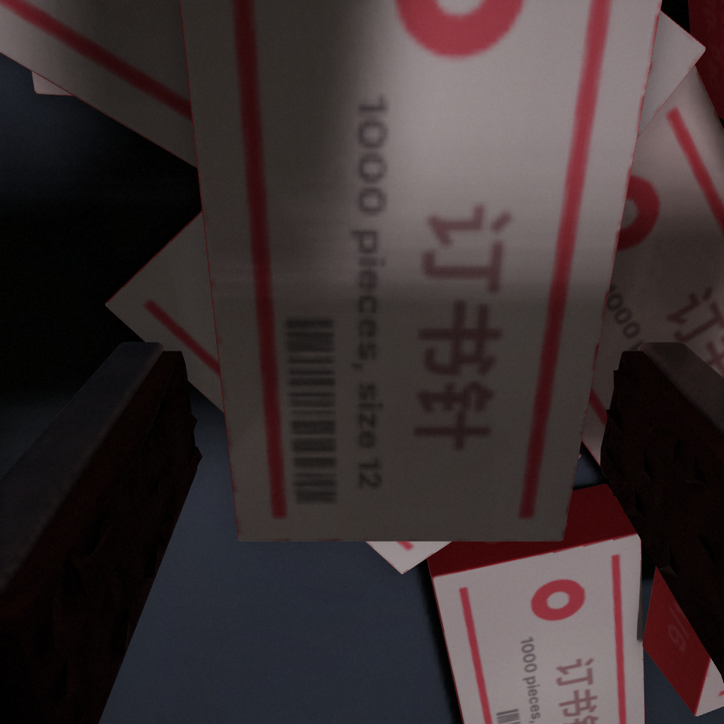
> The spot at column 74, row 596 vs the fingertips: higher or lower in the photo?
lower
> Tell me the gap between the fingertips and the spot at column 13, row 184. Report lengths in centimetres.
about 7.1 cm
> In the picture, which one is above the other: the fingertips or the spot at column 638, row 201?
the spot at column 638, row 201
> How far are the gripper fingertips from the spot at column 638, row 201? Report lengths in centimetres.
about 4.4 cm
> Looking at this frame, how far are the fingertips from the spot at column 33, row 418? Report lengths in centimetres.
about 7.6 cm
